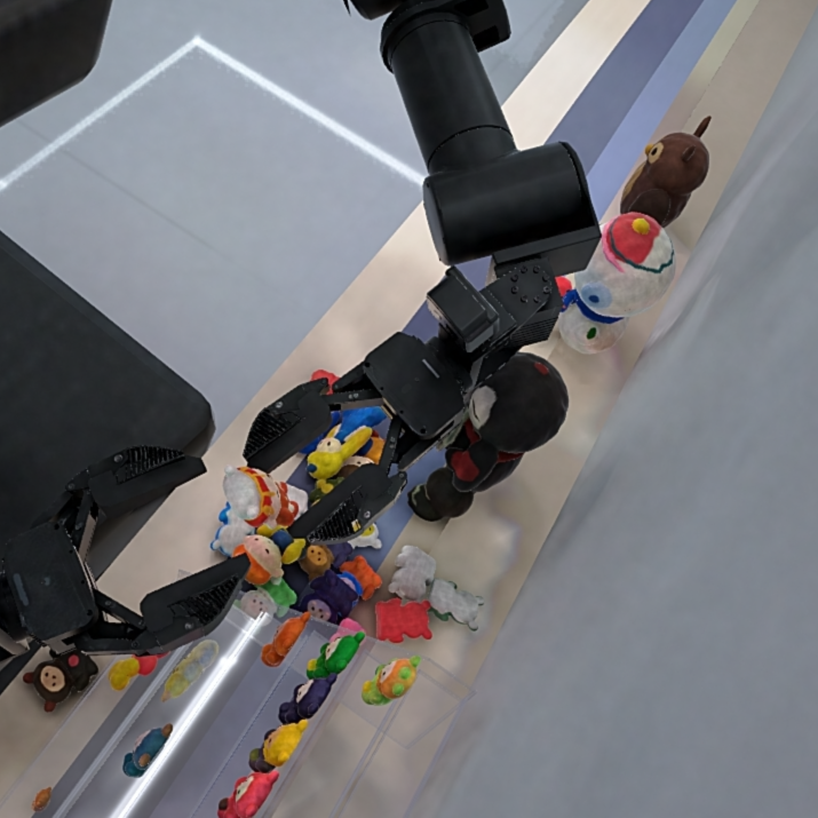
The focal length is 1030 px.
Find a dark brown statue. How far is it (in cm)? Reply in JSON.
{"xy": [688, 163], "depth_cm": 126.9}
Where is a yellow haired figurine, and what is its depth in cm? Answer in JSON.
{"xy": [365, 419], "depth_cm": 104.4}
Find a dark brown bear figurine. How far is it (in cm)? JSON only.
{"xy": [73, 666], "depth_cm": 85.4}
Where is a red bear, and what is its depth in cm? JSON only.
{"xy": [253, 792], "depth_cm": 71.3}
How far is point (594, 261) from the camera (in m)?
1.112
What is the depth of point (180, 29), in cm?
209.9
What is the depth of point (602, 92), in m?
1.562
